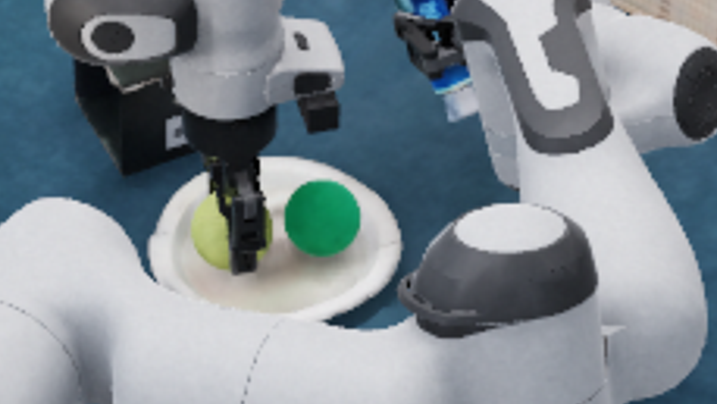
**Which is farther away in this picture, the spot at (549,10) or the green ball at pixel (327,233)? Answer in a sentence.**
That would be the green ball at pixel (327,233).

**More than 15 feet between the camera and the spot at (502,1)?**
No

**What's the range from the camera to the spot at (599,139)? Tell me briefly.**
7 feet from the camera.

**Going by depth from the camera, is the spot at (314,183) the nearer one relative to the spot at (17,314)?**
No

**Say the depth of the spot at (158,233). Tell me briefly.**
8 feet, roughly.

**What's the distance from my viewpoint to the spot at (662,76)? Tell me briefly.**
Roughly 7 feet.

